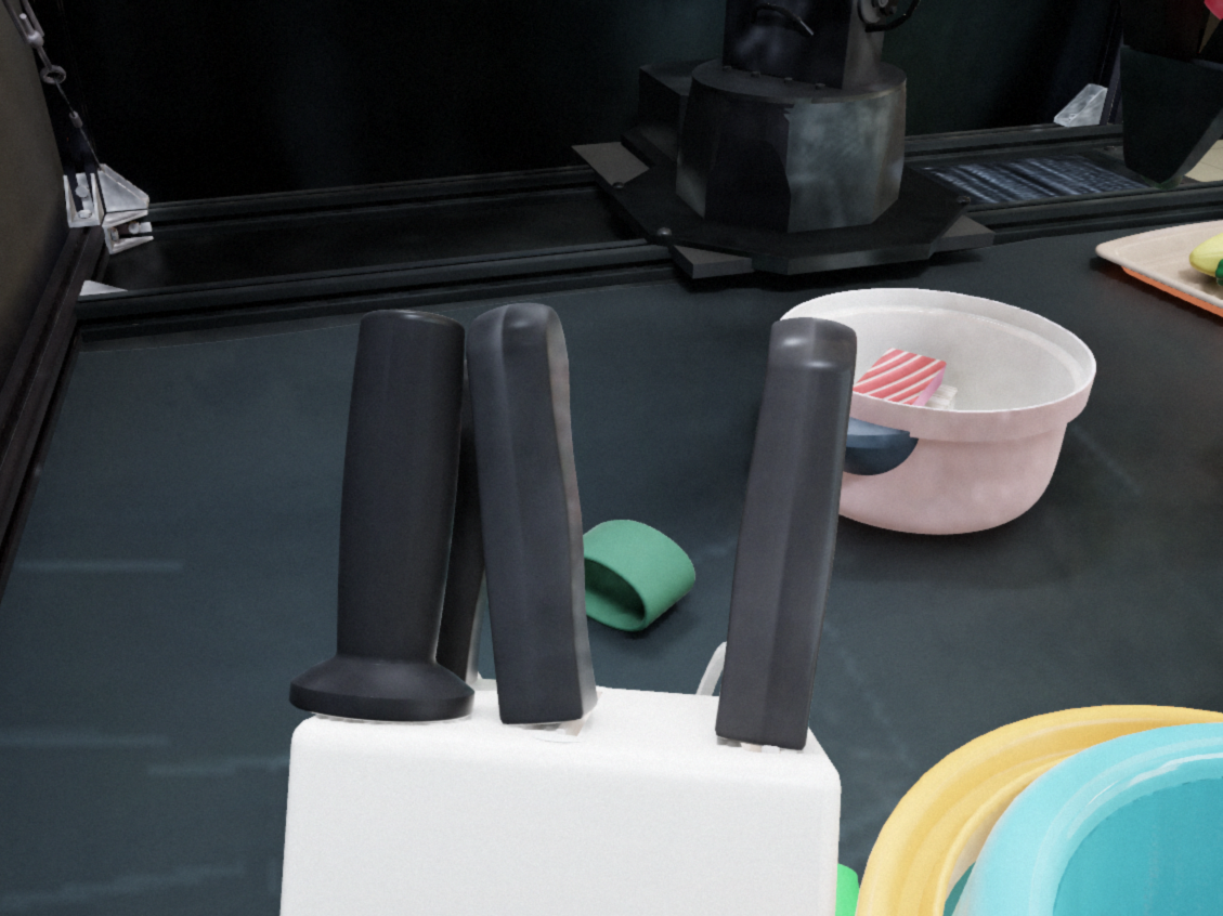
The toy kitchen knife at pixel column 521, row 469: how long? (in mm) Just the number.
55
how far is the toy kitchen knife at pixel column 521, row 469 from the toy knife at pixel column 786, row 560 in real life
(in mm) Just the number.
35
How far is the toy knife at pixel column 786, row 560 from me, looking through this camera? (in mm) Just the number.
133
